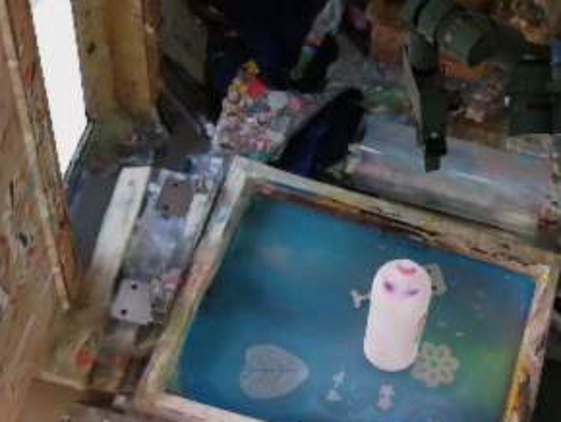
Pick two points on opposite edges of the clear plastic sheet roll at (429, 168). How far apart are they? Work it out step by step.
Physical span: about 30.8 cm
Edges: (360, 151), (545, 199)
Span in the image = sqrt((545 - 360)^2 + (199 - 151)^2) = 191 px
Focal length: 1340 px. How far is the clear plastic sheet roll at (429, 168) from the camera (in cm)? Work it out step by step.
Distance = focal length * physical span / span in the image = 1340 * 30.8 / 191 = 216.1 cm
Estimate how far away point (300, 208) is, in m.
2.166
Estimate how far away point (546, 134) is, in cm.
198.5
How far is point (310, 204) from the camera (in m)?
2.163
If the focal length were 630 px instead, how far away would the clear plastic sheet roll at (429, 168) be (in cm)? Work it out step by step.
Distance = focal length * physical span / span in the image = 630 * 30.8 / 191 = 101.6 cm
